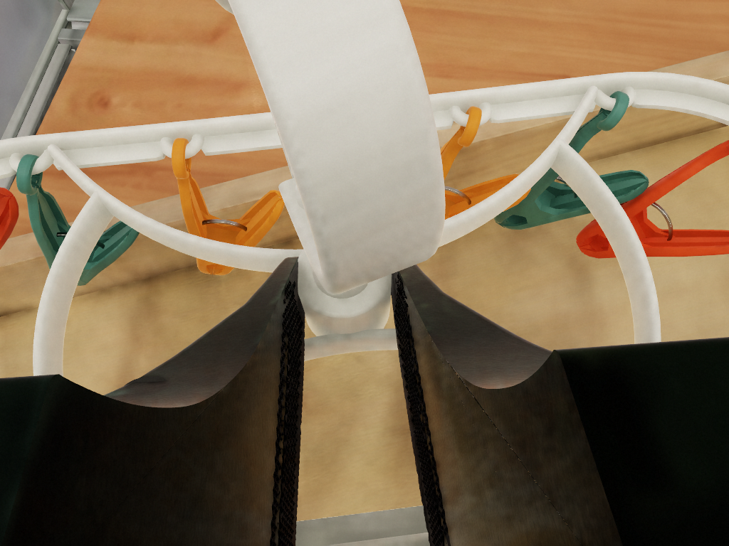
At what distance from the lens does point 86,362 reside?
0.304m

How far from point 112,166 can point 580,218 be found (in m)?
0.280

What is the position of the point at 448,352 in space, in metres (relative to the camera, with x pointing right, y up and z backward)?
(0.012, -0.011, -0.081)

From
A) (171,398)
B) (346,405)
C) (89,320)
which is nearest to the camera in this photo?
(171,398)

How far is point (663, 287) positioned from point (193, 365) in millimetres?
278

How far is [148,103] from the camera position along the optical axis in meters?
0.375

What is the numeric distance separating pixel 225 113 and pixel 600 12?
0.252m

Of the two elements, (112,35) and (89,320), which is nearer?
(89,320)

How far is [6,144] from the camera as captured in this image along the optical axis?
17.5 centimetres

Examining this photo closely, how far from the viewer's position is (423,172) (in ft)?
0.220

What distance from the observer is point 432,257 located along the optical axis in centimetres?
31.2

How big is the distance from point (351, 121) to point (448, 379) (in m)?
0.036

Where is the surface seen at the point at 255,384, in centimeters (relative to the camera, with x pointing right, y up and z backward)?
(-1.7, -1.7, -8.8)

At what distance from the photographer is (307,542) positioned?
131 mm

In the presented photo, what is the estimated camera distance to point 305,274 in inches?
5.55

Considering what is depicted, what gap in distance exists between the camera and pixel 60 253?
158mm
